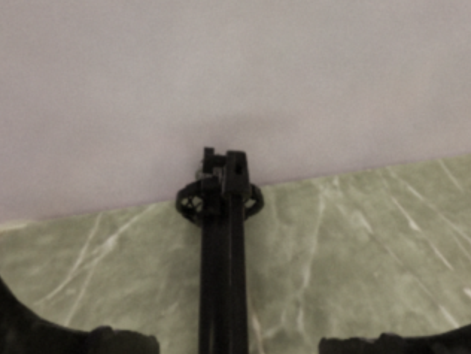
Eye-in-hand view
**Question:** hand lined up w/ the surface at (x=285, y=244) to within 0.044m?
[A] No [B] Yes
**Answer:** [A] No

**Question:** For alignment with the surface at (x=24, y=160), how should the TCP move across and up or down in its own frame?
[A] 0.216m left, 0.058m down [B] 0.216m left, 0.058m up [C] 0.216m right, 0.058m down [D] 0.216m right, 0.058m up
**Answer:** [B] 0.216m left, 0.058m up

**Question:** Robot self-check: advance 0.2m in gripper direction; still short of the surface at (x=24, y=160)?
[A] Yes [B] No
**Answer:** [B] No

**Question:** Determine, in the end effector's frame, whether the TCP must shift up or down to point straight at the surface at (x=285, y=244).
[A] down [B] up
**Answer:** [A] down

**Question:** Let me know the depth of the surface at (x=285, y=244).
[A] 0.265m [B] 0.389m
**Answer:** [A] 0.265m

